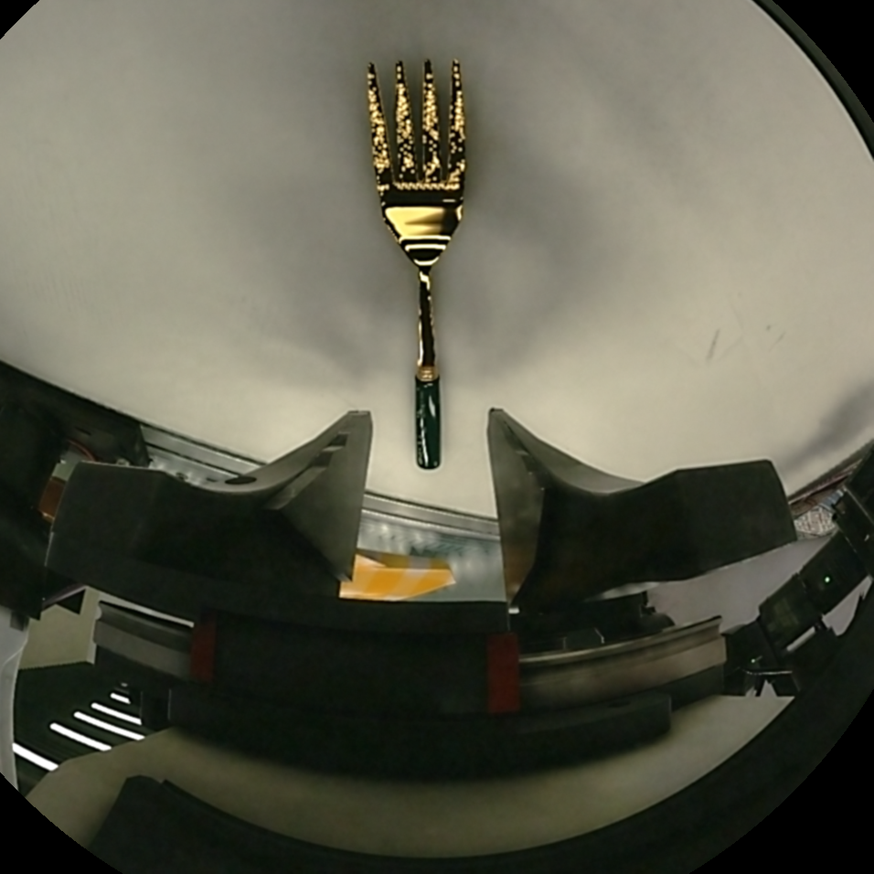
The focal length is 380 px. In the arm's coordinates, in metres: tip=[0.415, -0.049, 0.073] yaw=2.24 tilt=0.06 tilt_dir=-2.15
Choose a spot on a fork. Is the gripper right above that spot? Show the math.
Fork: at (421, 228)
Where the gripper would land: (428, 386)
Gap right in the image ≈ -0.001 m
Gap up in the image ≈ 0.065 m
Image right, in the arm's axes = (cos(yaw), sin(yaw)) = (cos(2.24), sin(2.24)) = (-0.620, 0.784)
Image up, in the arm's axes = (-sin(yaw), cos(yaw)) = (-0.784, -0.620)
Move = gap right × image right + gap up × image up = -0.001 × (-0.620, 0.784) + 0.065 × (-0.784, -0.620) = (-0.050, -0.041) m
Target = tip + move = (0.415, -0.049) + (-0.050, -0.041) = (0.365, -0.090) m
Length of the move = √((-0.050)² + (-0.041)²) = 0.065 m
Lined up (within 0.02 m)? 0.065 ≥ 0.02, so no
